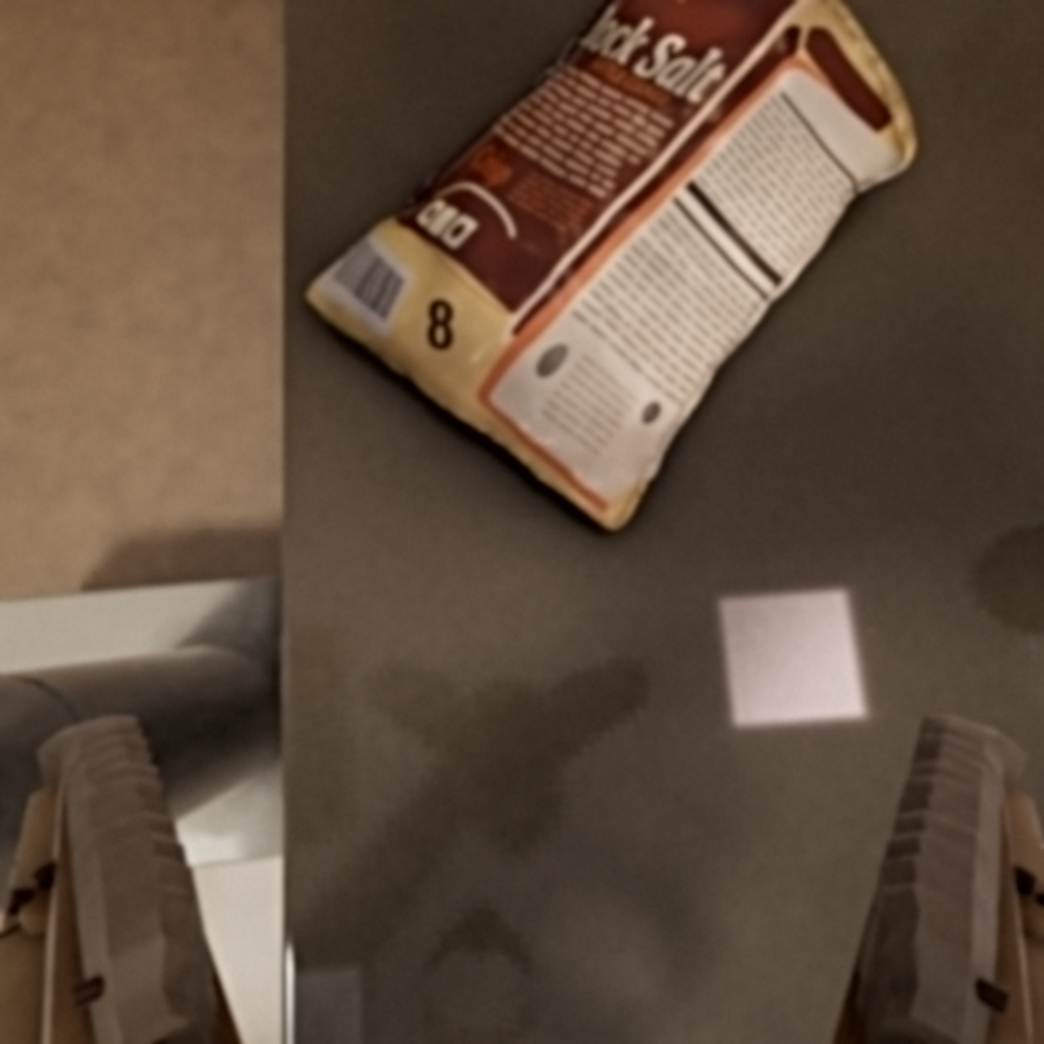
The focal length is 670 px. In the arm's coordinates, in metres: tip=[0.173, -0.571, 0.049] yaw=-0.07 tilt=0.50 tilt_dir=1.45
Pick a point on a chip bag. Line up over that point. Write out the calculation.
Chip bag: at (659, 249)
Spot straight below the gripper: (516, 676)
Offset right in the picture ≈ 0.059 m
Offset up in the picture ≈ 0.178 m
Picture right, in the arm's axes = (cos(yaw), sin(yaw)) = (cos(-0.07), sin(-0.07)) = (0.998, -0.070)
Picture up, in the arm's axes = (-sin(yaw), cos(yaw)) = (0.070, 0.998)
Move = offset right × picture right + offset up × picture up = 0.059 × (0.998, -0.070) + 0.178 × (0.070, 0.998) = (0.071, 0.174) m
Goal = tip + move = (0.173, -0.571) + (0.071, 0.174) = (0.244, -0.397) m
Length of the move = √(0.071² + 0.174²) = 0.188 m
Lined up before moving (within 0.02 m)? 0.188 ≥ 0.02, so no
